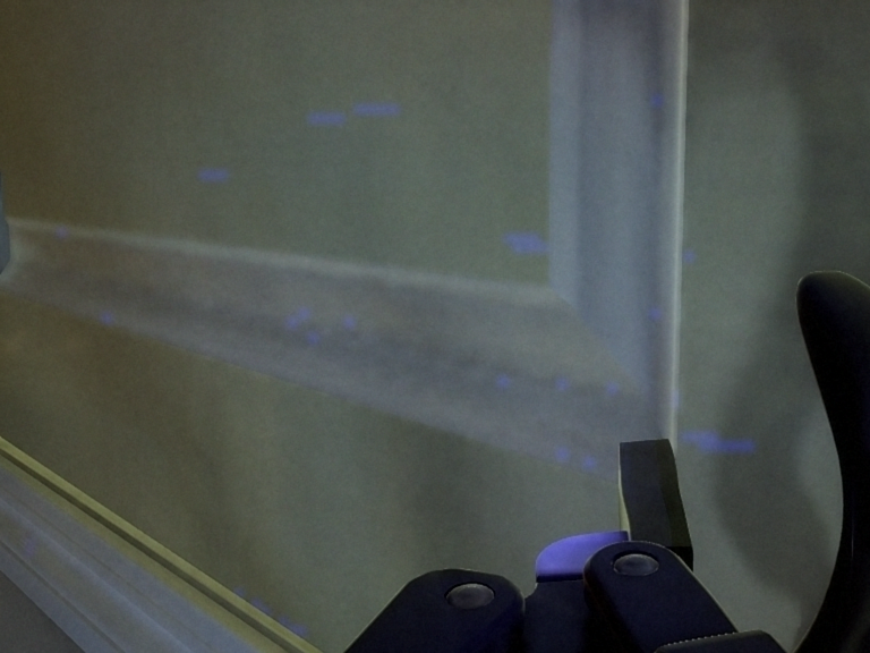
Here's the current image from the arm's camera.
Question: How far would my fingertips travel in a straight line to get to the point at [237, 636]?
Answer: 340 mm

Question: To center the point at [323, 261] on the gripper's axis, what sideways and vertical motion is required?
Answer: left: 128 mm, down: 12 mm

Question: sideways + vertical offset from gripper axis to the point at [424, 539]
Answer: left: 86 mm, down: 90 mm

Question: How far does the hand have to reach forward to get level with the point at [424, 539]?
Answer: 157 mm

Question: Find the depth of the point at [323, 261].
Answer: 381 mm

